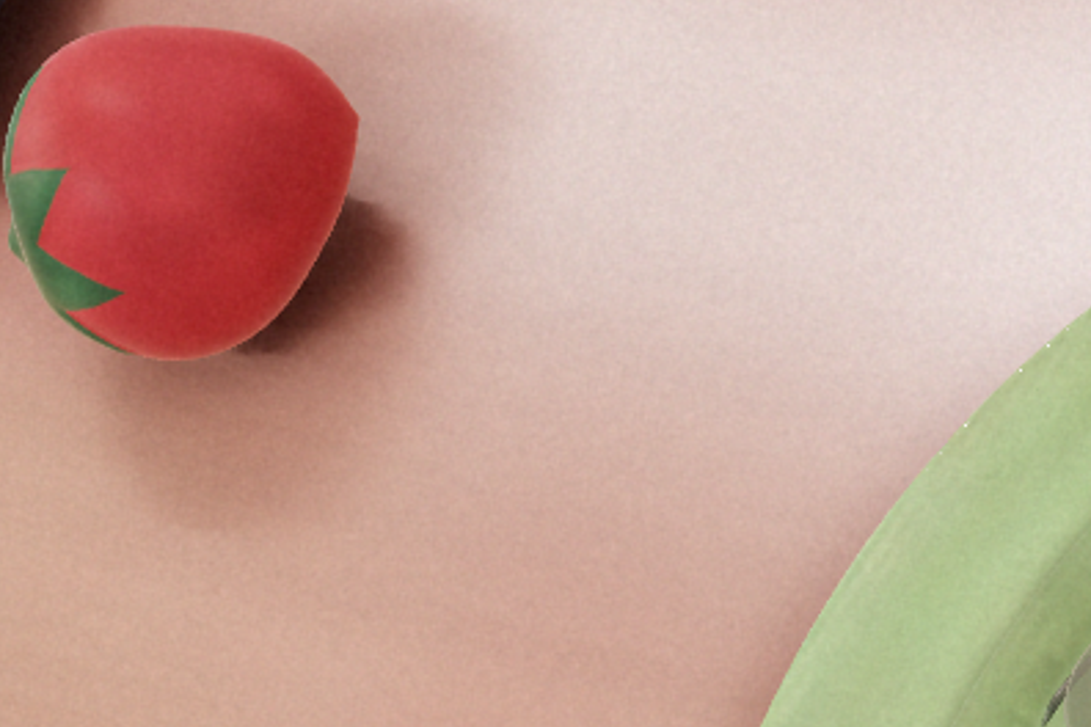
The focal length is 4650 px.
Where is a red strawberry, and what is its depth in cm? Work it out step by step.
Pixel: (208, 194)
Edge pixels: (3, 162), (336, 218)
Apparent size = sqrt((336 - 3)**2 + (218 - 162)**2) = 338 px
True size ~ 5.2 cm
Depth = focal length * true size / apparent size = 4650 * 5.2 / 338 = 71.5 cm
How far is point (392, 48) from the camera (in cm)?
75.8
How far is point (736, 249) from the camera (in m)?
0.712
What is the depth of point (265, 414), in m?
0.728
